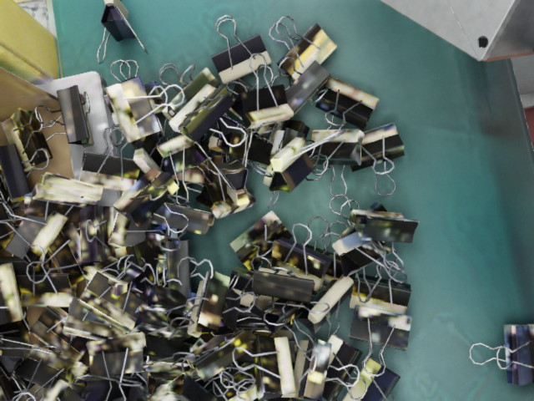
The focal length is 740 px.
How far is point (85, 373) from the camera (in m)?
0.503
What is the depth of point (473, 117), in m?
0.561
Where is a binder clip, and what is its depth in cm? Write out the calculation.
Location: (284, 290)
Edges: (277, 325), (286, 268)
Apparent span = sqrt((286 - 277)^2 + (325 - 268)^2) = 58 px
Real span ≈ 3.9 cm
Distance = focal length * real span / apparent span = 740 * 3.9 / 58 = 49.8 cm
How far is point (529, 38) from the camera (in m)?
0.370
